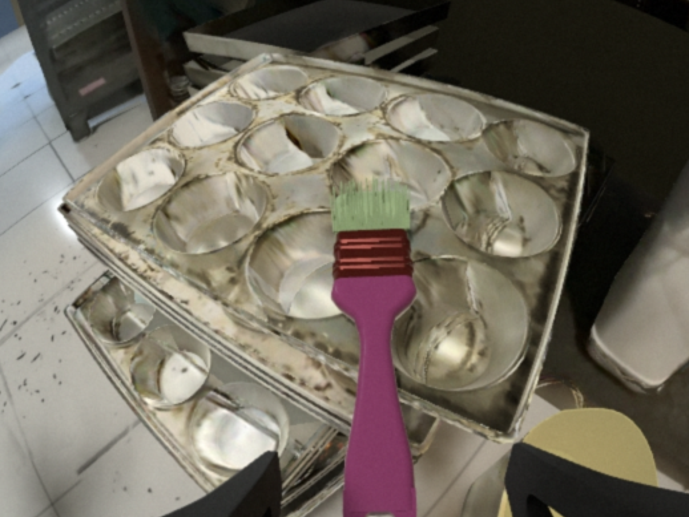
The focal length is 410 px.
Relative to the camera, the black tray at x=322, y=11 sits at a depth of 68 centimeters.
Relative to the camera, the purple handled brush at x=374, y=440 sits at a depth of 13 centimeters.
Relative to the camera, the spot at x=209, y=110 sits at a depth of 35 centimeters.
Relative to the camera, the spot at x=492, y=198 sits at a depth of 26 centimeters.
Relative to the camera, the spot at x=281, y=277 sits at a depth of 24 centimeters.
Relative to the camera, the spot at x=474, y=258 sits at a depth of 21 centimeters.
